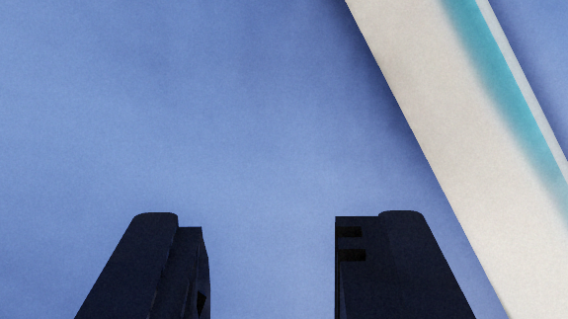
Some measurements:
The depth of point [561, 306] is 8 cm.
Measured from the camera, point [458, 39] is 7 cm away.
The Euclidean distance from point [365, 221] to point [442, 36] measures 2 cm.
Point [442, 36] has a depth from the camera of 7 cm.
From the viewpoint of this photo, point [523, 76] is 7 cm away.
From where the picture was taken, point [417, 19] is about 7 cm away.
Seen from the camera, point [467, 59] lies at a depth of 7 cm.
